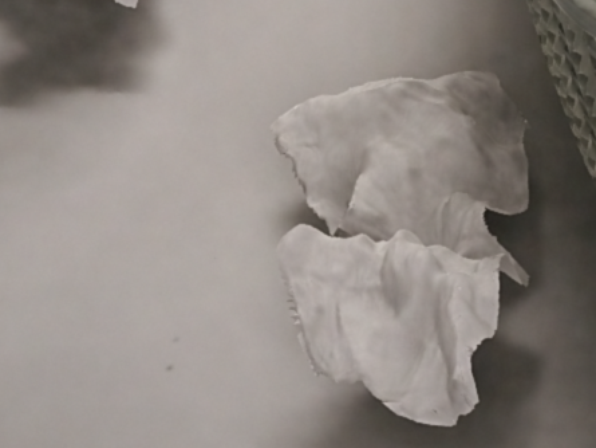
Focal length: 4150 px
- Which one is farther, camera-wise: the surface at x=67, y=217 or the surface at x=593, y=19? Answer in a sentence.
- In this photo, of the surface at x=67, y=217 and the surface at x=593, y=19, the more distant one is the surface at x=67, y=217.
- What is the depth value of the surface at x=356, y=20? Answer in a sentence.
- By my estimate, the surface at x=356, y=20 is 31.6 inches from the camera.
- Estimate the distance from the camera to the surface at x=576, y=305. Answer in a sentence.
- The distance between the lens and the surface at x=576, y=305 is 28.9 inches.
